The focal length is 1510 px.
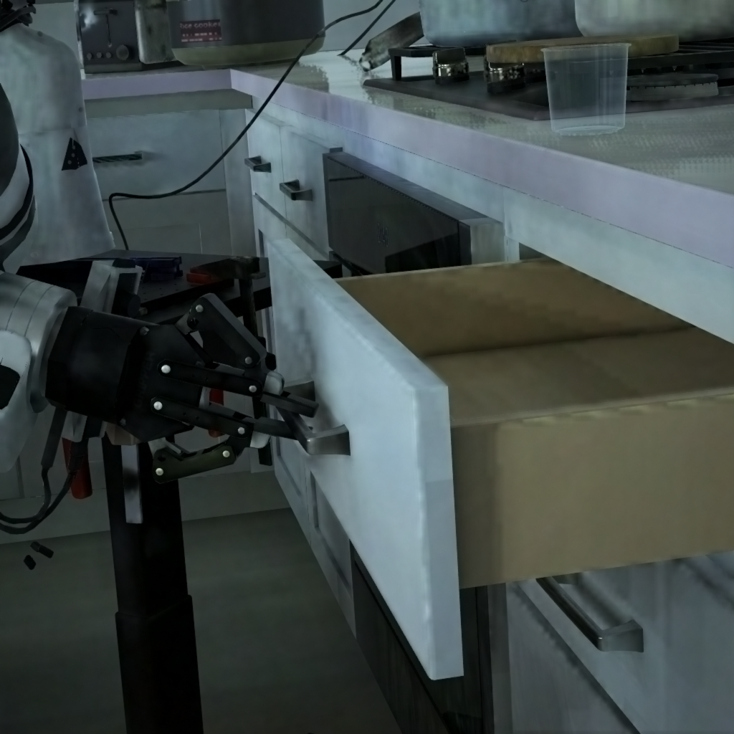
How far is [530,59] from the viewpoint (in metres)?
1.345

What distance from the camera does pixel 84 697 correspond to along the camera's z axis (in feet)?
7.888

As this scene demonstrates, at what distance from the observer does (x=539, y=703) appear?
129.9 centimetres

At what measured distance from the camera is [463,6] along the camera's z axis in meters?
1.830

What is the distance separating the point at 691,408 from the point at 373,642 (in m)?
1.305

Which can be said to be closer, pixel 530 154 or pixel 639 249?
pixel 639 249

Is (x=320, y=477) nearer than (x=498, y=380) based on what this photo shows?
Yes

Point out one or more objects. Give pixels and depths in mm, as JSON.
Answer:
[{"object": "clear cup", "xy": [575, 73], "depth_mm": 1142}]

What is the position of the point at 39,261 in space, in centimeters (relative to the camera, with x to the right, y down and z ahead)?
(-35.2, -11.3, 161.9)

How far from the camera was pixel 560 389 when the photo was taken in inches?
44.44

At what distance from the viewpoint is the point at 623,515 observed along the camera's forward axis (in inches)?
32.38

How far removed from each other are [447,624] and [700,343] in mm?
538

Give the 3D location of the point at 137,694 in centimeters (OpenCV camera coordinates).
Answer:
(-26.2, 37.5, 172.2)

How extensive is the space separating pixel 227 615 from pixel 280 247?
1.585 metres

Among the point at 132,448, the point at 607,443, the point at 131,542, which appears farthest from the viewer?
the point at 131,542

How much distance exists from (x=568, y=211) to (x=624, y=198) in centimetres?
21.8

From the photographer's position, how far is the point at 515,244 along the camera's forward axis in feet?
4.236

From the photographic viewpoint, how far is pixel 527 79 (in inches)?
62.85
